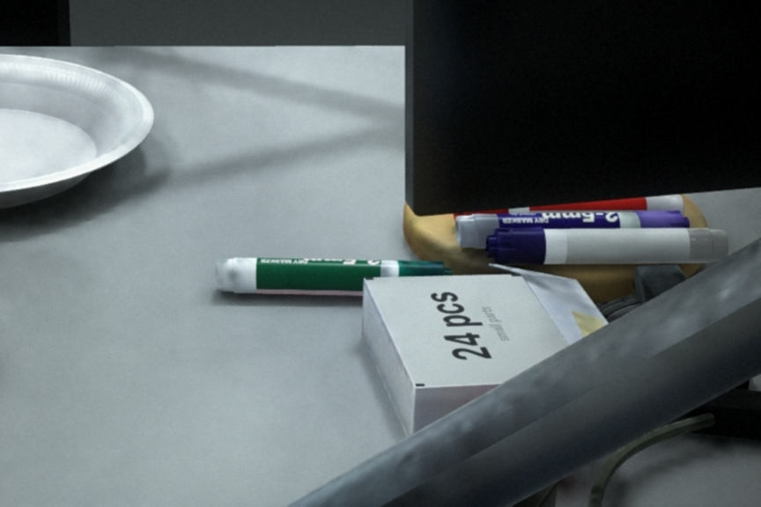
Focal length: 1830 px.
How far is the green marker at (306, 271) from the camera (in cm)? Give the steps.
Actual span ≈ 1.8 cm
Opposite edges: (306, 293), (307, 258)
Span in the image = √((307 − 306)² + (293 − 258)²) = 35 px
Distance = focal length × actual span ÷ span in the image = 1830 × 1.8 ÷ 35 = 94.1 cm
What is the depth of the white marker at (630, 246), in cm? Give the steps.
Actual span ≈ 9.6 cm
Opposite edges: (546, 246), (728, 246)
Span in the image = 728 − 546 = 182 px
Distance = focal length × actual span ÷ span in the image = 1830 × 9.6 ÷ 182 = 96.5 cm
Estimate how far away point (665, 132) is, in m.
0.662
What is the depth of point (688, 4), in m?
0.645
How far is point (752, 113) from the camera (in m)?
0.667
